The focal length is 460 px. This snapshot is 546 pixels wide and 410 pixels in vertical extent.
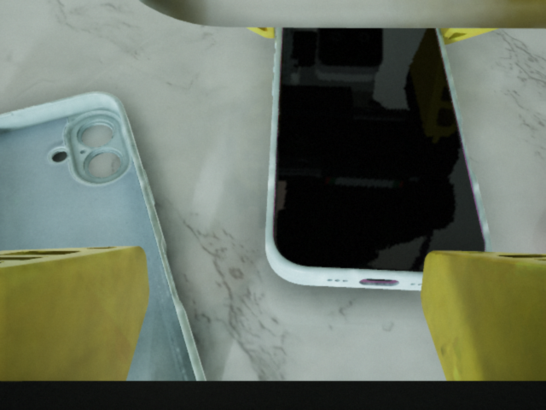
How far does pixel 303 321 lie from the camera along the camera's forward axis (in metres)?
0.161

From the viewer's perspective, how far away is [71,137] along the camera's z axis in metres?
0.202

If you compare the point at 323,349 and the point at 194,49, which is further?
the point at 194,49

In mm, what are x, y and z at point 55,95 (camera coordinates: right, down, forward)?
(-105, -53, 220)

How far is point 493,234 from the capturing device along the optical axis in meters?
0.181

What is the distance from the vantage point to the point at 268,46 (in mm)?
241

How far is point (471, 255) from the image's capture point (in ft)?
0.275

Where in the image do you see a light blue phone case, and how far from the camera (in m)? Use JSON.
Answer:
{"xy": [299, 275], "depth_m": 0.145}

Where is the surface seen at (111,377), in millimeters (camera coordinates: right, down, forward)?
(-30, 32, 85)

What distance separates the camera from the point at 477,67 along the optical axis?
0.234 m

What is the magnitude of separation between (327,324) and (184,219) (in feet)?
0.226

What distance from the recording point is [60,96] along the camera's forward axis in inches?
8.64

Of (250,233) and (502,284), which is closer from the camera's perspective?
(502,284)

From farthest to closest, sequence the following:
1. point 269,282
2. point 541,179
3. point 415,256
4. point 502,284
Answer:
1. point 541,179
2. point 269,282
3. point 415,256
4. point 502,284

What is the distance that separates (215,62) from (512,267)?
195 mm

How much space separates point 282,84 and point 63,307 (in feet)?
0.464

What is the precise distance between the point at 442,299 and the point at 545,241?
0.110m

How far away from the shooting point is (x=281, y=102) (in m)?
0.182
